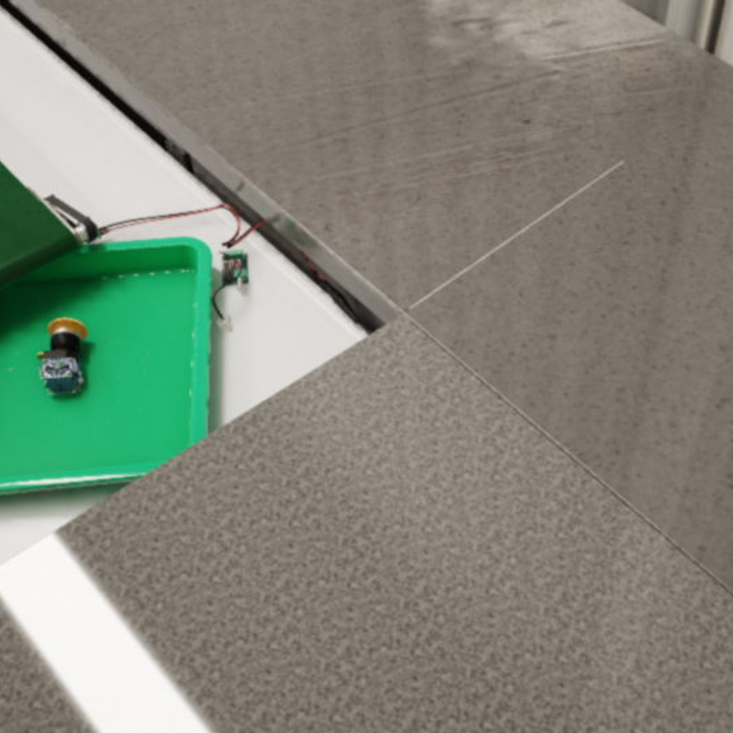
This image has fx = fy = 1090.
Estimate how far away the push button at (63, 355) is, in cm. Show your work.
True size ≈ 4.0 cm
Opposite edges: (38, 354), (79, 357)
Size in pixels = √((79 − 38)² + (357 − 354)²) = 41 px
Depth = focal length × true size ÷ size in pixels = 1090 × 4.0 ÷ 41 = 106.3 cm
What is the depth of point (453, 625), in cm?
82.9
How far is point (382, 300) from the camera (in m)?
1.055
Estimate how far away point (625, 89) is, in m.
1.272
